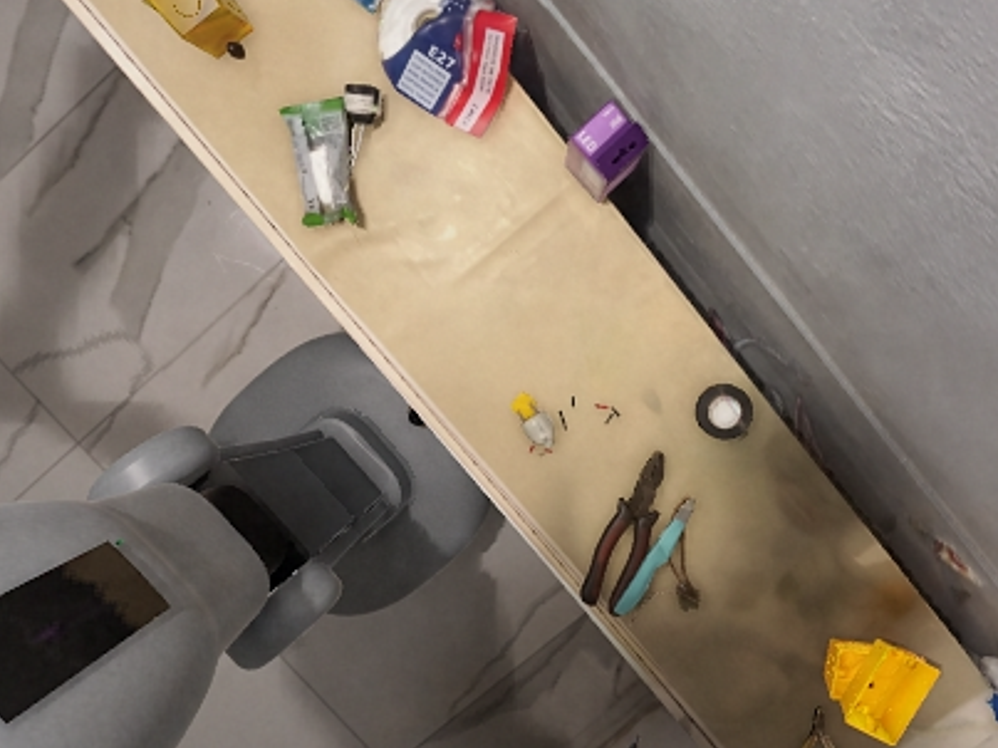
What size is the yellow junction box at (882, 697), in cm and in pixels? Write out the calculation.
Actual size ≈ 10.6 cm
Edges: (863, 730), (909, 654)
Size in the image = √((909 - 863)² + (730 - 654)²) = 89 px
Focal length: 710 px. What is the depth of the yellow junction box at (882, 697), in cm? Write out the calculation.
Depth = focal length × actual size / size in the image = 710 × 10.6 / 89 = 84.6 cm
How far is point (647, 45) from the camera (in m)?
0.568
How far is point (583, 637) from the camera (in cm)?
180.3
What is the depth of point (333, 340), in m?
1.454
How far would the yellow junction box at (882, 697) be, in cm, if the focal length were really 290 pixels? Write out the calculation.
Depth = focal length × actual size / size in the image = 290 × 10.6 / 89 = 34.5 cm
